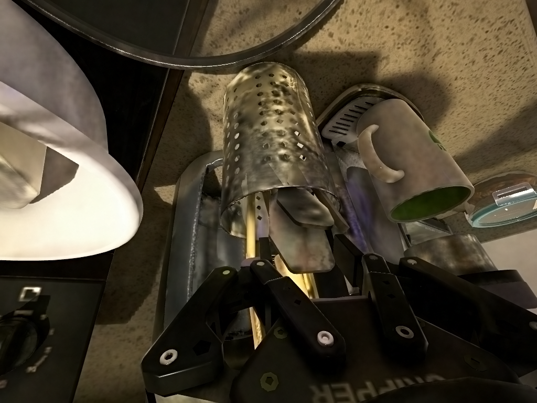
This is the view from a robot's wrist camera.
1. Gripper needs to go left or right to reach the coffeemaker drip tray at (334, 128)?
Right.
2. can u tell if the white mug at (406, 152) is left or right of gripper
Right.
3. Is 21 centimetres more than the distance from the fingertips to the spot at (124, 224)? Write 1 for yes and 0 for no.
1
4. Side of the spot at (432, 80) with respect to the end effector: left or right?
Right.
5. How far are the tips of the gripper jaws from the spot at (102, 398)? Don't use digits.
Forty-two centimetres.
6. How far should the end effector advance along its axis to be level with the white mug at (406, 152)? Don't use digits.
Eight centimetres.
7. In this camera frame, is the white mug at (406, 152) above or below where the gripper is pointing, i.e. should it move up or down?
Up.
